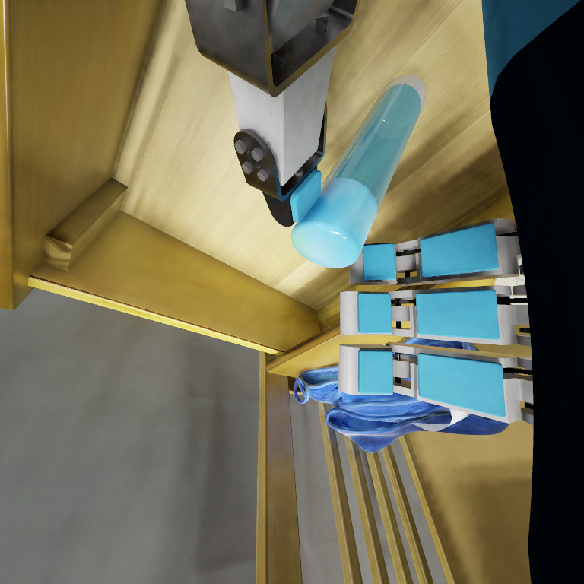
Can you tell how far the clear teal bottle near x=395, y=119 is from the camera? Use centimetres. ~12.4 cm.
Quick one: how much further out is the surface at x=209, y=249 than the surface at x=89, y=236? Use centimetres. ~9.6 cm.
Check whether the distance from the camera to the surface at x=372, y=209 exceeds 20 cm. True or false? False.
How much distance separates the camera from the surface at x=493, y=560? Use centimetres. ~29.5 cm.
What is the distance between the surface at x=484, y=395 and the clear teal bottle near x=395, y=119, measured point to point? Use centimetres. ~15.3 cm.
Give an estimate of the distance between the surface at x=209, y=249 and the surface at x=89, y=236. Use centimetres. ~11.2 cm.
